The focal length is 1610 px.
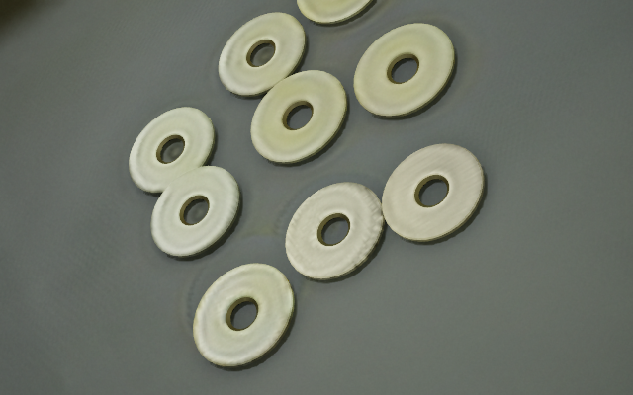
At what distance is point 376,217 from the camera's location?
44.9cm

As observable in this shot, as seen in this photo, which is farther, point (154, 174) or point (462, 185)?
point (154, 174)

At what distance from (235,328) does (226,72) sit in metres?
0.09

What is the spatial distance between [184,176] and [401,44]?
7.8 cm

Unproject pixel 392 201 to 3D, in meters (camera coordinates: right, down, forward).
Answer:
(0.021, 0.001, 0.449)

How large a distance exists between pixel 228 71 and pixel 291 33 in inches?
0.92

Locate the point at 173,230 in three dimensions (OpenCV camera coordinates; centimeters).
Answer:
(-4.3, 1.0, 48.3)

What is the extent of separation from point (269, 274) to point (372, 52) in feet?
0.25

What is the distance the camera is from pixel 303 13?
19.84 inches

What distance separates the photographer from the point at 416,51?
0.47 metres

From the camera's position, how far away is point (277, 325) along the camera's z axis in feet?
1.47

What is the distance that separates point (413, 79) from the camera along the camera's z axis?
468mm

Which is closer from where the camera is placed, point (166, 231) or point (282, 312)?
point (282, 312)

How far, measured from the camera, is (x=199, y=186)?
0.49 m

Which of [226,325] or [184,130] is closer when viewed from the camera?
[226,325]

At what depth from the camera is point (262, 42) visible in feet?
1.66

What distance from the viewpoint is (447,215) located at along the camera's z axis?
0.44 metres
